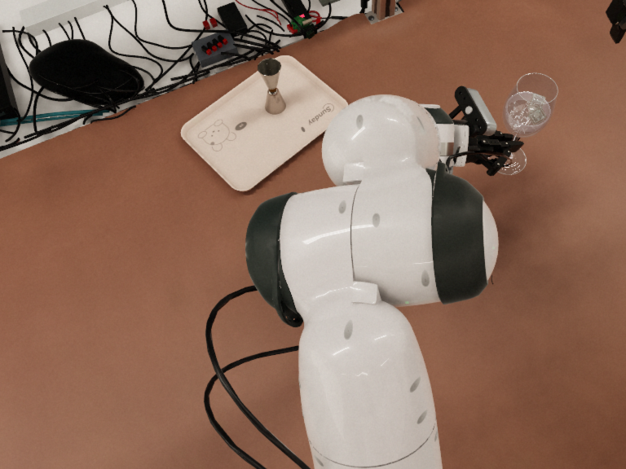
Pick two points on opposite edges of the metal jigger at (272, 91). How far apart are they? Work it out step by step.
True size ~ 12.4 cm
Opposite edges: (268, 57), (275, 114)
Size in pixels = sqrt((275 - 268)**2 + (114 - 57)**2) = 57 px
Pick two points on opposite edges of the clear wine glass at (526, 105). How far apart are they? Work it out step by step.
True size ~ 7.8 cm
Opposite edges: (507, 96), (550, 118)
Size in pixels = sqrt((550 - 507)**2 + (118 - 96)**2) = 48 px
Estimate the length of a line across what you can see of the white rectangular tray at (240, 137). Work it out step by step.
True size ~ 30.2 cm
Opposite edges: (208, 163), (317, 78)
Size in pixels = sqrt((317 - 208)**2 + (163 - 78)**2) = 138 px
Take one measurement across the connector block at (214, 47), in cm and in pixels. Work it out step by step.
True size ~ 9.0 cm
Opposite edges: (196, 55), (233, 41)
Size in pixels = sqrt((233 - 196)**2 + (55 - 41)**2) = 40 px
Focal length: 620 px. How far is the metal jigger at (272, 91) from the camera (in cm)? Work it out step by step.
Distance = focal length * true size / size in pixels = 620 * 12.4 / 57 = 134.9 cm
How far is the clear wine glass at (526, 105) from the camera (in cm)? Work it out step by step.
Distance = focal length * true size / size in pixels = 620 * 7.8 / 48 = 100.8 cm
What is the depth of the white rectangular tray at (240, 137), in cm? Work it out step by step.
Distance = focal length * true size / size in pixels = 620 * 30.2 / 138 = 135.7 cm
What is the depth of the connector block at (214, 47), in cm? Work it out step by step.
Distance = focal length * true size / size in pixels = 620 * 9.0 / 40 = 139.5 cm
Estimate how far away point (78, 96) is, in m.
1.351
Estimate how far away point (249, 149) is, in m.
1.265
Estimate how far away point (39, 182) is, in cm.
126.9
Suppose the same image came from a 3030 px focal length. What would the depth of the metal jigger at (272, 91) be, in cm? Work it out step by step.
Distance = focal length * true size / size in pixels = 3030 * 12.4 / 57 = 659.2 cm
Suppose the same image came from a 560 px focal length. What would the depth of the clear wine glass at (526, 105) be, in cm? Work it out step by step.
Distance = focal length * true size / size in pixels = 560 * 7.8 / 48 = 91.0 cm
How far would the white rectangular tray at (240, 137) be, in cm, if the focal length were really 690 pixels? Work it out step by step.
Distance = focal length * true size / size in pixels = 690 * 30.2 / 138 = 151.0 cm
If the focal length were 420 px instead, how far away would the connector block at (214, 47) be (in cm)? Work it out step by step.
Distance = focal length * true size / size in pixels = 420 * 9.0 / 40 = 94.5 cm
